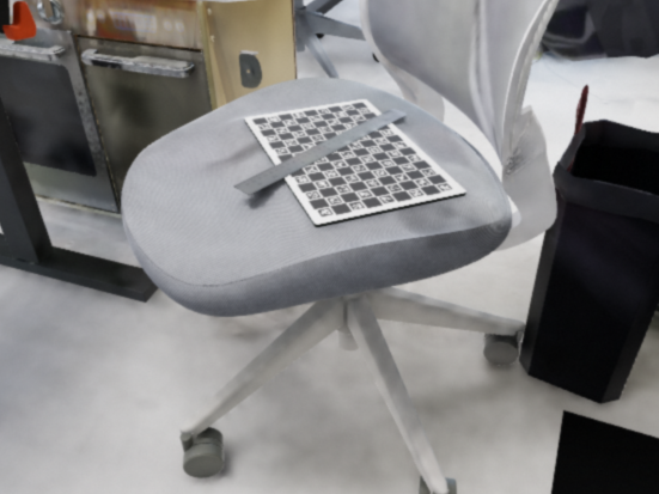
How far into the scene is the calibration chart at [366, 170], counting from the camera, in inches? Digits only. 32.3
Say the depth of the point at [343, 148]. Answer in inches. Digits only. 34.2
What's the camera-distance offset of the point at [19, 367] beyond the black bin at [628, 193], in inches? Digits only. 12.4
How far from the camera would you say the steel rule at [256, 181] is, in inches? Digits only. 31.2
Is the point at [221, 310] less than 20 in away from where the picture was taken? Nope
I'm trying to figure out if the point at [345, 418] or the point at [429, 63] is closer to the camera. Which? point at [429, 63]
Between the steel rule at [256, 181] and the black bin at [628, 193], how far is it, in inches? Digits only. 19.7
